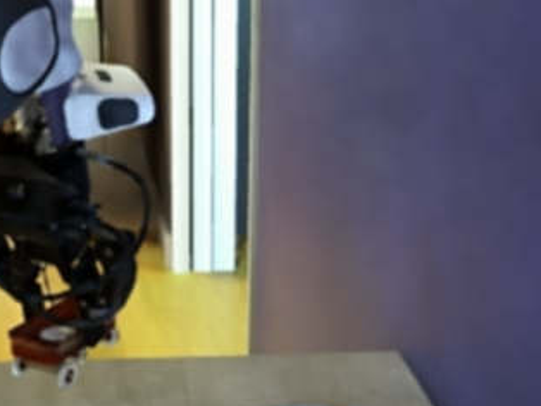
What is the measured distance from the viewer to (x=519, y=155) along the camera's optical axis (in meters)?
0.893

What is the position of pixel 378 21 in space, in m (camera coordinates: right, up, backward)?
(0.111, 0.189, -1.257)

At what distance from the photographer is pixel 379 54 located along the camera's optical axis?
4.118 feet

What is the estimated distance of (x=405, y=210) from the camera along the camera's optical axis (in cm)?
118.3

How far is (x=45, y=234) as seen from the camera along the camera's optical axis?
0.745 m

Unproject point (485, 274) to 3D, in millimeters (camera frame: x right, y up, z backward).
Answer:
(169, -57, -972)

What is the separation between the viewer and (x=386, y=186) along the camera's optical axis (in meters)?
1.247

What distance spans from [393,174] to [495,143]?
285mm

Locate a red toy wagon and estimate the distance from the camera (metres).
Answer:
[23, 348], 0.889 metres

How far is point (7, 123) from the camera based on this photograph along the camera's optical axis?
0.792 m

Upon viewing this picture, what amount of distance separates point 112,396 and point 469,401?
0.324 metres

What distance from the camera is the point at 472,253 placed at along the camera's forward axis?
998 mm

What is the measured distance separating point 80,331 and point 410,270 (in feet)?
1.273

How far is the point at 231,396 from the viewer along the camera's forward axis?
1.114 meters
